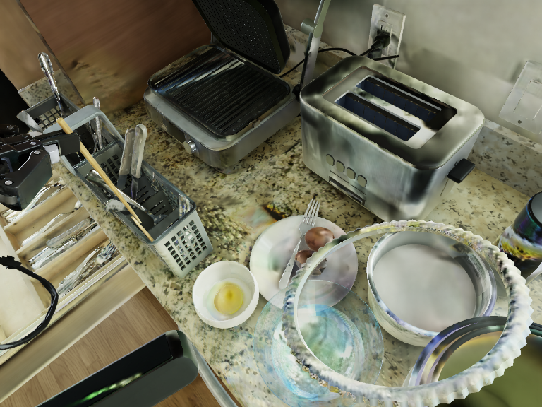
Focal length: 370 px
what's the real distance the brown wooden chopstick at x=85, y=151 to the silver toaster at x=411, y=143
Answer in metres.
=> 0.446
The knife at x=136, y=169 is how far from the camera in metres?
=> 0.648
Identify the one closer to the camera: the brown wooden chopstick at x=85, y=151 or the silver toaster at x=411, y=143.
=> brown wooden chopstick
